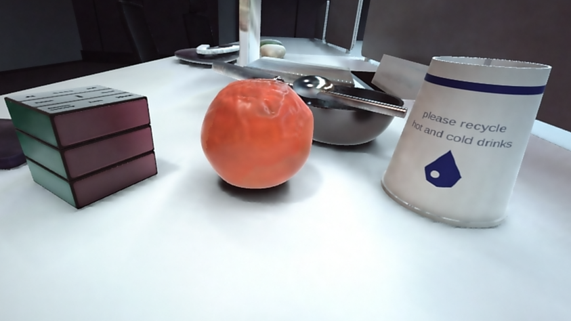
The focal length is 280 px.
Q: Based on this photo, what's the distance between the paper cup at x=483, y=131 and the thin upright slab at x=247, y=19? (Unit: inches) Roughly is fine. Format: JSON
A: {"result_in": 17}
Q: How far is the thin upright slab at x=247, y=19 from where the picture was taken? (Unit: inches) Roughly is fine. Format: JSON
A: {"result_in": 19}
Q: 8.7 inches: is the puzzle cube at x=97, y=126 farther than that from the camera? Format: JSON
A: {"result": false}
